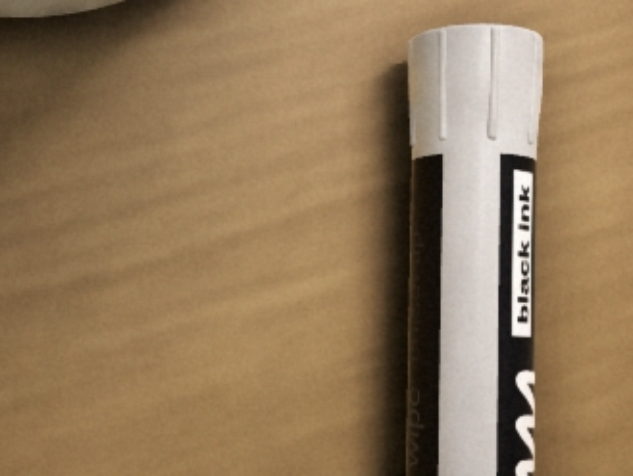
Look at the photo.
- Camera-to-spot at pixel x=318, y=64 range? I need it in inches.
- 6.8 inches
- Let me know the depth of the dry erase marker near x=468, y=384. I need it in inches.
- 6.2 inches
- Is the spot at pixel x=104, y=124 farther from the camera than the spot at pixel x=612, y=0? (yes/no)
- No
- Is the spot at pixel x=301, y=95 out past 14 inches from the camera? (yes/no)
- No
- Tell me the distance from the viewpoint to the spot at pixel x=139, y=343. I need it in inches.
- 6.4 inches
